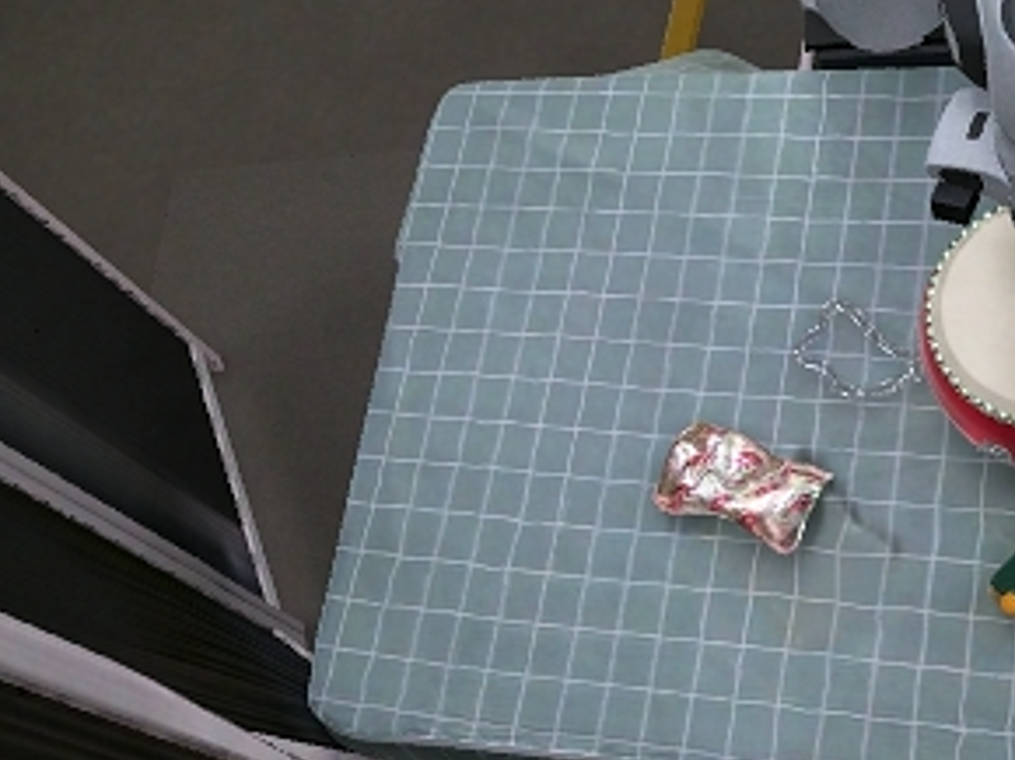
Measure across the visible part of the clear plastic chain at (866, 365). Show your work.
Physical span ~ 10.0 cm
Edge pixels: (814, 325), (896, 388)
Span in pixels = sqrt((896 - 814)**2 + (388 - 325)**2) = 103 px
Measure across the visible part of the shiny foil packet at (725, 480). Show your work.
Physical span ~ 14.7 cm
Edge pixels: (665, 459), (811, 511)
Span in pixels = sqrt((811 - 665)**2 + (511 - 459)**2) = 155 px
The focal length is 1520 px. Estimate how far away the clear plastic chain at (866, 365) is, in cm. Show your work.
Distance from the camera = focal length * physical span / span in pixels = 1520 * 10.0 / 103 = 147.6 cm
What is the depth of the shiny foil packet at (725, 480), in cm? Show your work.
Distance from the camera = focal length * physical span / span in pixels = 1520 * 14.7 / 155 = 144.2 cm
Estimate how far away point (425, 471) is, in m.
1.50
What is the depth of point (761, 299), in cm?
148.2
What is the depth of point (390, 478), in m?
1.50
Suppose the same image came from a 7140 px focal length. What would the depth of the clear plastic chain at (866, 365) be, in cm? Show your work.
Distance from the camera = focal length * physical span / span in pixels = 7140 * 10.0 / 103 = 693.2 cm
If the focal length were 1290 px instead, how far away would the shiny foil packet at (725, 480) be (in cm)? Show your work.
Distance from the camera = focal length * physical span / span in pixels = 1290 * 14.7 / 155 = 122.3 cm
